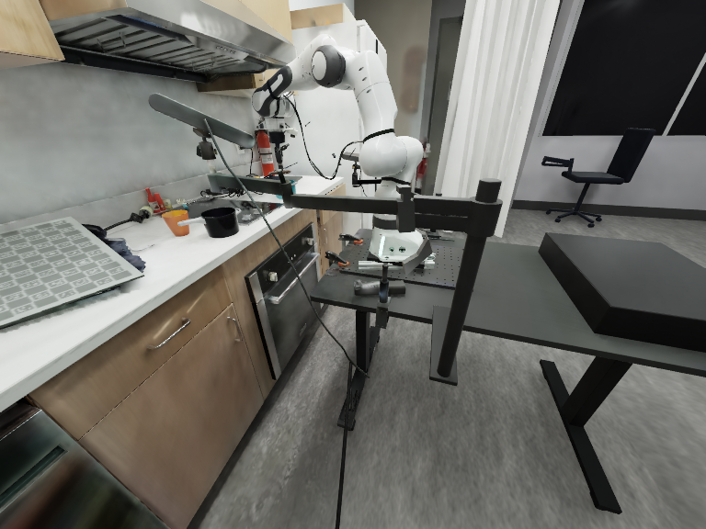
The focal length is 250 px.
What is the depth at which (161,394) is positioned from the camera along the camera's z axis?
2.198 feet

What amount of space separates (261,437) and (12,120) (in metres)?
1.408

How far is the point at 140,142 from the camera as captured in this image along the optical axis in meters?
1.099

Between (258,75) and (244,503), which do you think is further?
(258,75)

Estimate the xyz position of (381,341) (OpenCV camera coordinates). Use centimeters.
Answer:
(17.9, 49.0, 162.3)

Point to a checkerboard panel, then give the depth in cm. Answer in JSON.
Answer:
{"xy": [81, 259], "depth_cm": 64.3}

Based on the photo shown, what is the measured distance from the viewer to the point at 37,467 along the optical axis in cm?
44.8

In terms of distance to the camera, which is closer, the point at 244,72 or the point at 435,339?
the point at 435,339

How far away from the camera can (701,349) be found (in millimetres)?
594

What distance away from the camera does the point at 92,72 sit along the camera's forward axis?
3.022 feet

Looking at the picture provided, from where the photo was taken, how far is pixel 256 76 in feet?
4.028

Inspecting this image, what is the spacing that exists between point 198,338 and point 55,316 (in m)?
0.299

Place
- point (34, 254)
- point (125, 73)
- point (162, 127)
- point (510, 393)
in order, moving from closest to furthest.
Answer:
point (34, 254) < point (125, 73) < point (162, 127) < point (510, 393)

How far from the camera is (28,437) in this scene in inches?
16.62

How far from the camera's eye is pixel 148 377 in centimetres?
62.8

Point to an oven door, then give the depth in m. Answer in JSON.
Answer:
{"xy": [276, 316], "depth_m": 1.136}

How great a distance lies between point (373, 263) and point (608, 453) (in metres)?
1.286

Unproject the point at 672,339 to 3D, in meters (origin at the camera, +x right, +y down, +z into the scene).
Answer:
(0.758, 0.178, 0.603)

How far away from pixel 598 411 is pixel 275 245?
171.0 centimetres
